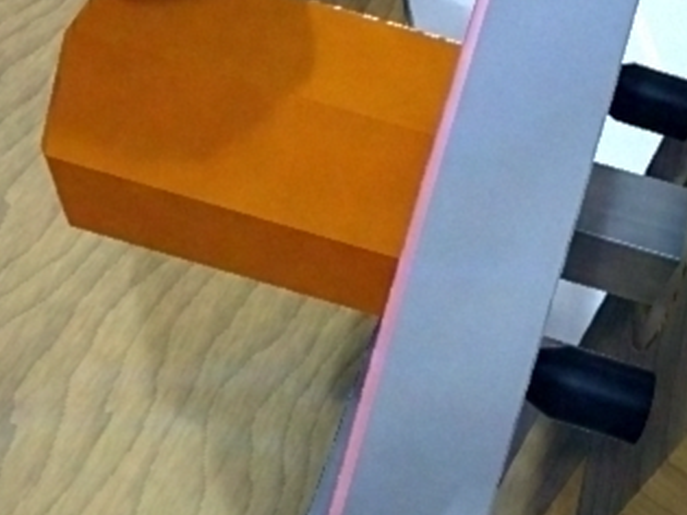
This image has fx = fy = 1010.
Which of the spot at (472, 190) and the spot at (186, 40) is the camera farther from? Use a full sentence.
Answer:
Seen from the camera, of the spot at (472, 190) and the spot at (186, 40) the further one is the spot at (186, 40).
Please report the distance between the lens and the spot at (367, 62). Answer in m. Use a full sentence.
Answer:
In this image, the depth of the spot at (367, 62) is roughly 0.080 meters.
closer one? the spot at (275, 452) / the spot at (249, 171)
Use a full sentence.
Answer:
In this photo, of the spot at (275, 452) and the spot at (249, 171), the one closer to the camera is the spot at (249, 171).
How far off is the spot at (310, 118) from whoever took this picture, in m? Use a full sentence.
Answer:
From the lens, the spot at (310, 118) is about 0.078 meters away.
Length of the straight line joining the spot at (249, 171) and the spot at (472, 190), in m? Use a full sentence.
Answer:
The direct distance between the spot at (249, 171) and the spot at (472, 190) works out to 0.050 meters.
Guess how far the spot at (651, 271) is from the lens. Answer in m. Use a full sentence.
Answer:
In this image, the depth of the spot at (651, 271) is roughly 0.083 meters.
